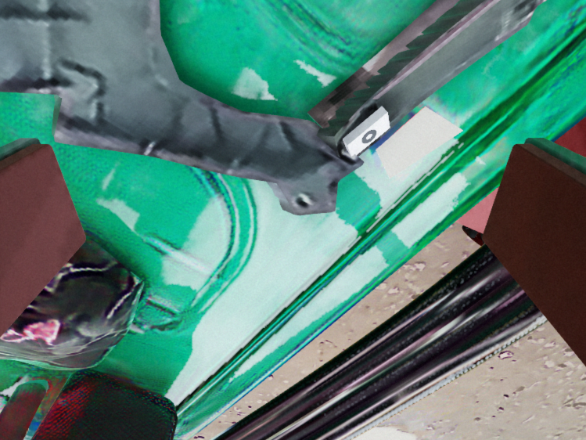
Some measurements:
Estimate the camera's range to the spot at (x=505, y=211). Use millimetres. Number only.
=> 72
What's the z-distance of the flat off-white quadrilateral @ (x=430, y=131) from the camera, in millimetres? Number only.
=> 158
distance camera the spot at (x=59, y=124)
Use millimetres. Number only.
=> 130
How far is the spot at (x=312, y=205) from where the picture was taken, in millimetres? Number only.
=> 153
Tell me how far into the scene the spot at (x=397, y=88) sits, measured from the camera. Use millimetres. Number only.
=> 140
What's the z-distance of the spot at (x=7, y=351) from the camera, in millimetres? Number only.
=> 183
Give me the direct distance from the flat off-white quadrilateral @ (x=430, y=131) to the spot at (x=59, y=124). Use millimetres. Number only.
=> 153
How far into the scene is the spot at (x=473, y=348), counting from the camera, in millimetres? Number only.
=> 202
